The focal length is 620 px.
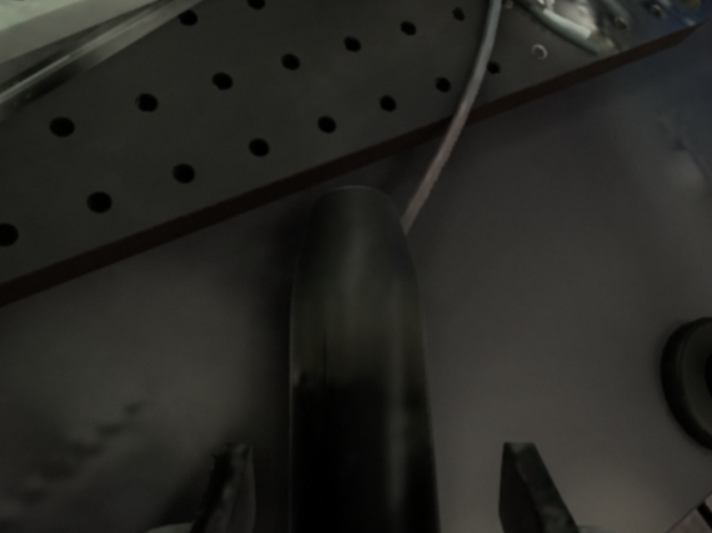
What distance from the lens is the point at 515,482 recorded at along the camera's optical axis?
0.454 feet

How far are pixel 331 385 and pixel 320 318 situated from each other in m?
0.018

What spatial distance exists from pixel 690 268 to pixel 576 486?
10.8 centimetres

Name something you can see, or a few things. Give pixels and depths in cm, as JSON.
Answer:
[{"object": "black cylinder", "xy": [375, 484], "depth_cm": 14.8}]

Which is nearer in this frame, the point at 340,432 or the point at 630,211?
the point at 340,432

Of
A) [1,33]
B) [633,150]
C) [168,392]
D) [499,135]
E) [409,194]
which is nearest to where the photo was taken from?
[1,33]

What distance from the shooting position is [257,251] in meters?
0.201

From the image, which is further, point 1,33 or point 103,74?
point 103,74

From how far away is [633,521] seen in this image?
211mm

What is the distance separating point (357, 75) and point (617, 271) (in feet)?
0.412

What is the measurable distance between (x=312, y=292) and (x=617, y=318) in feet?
0.429

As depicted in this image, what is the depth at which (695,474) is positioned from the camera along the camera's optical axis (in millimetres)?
225

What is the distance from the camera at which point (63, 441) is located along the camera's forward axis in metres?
0.165

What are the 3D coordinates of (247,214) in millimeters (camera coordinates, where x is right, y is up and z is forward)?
(-35, 17, 204)

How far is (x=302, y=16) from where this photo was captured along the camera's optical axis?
0.218m

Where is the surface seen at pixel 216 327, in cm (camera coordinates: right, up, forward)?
(-4.2, -1.9, 18.8)

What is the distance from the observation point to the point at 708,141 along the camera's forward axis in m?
0.289

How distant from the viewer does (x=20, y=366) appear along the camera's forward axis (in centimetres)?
16.8
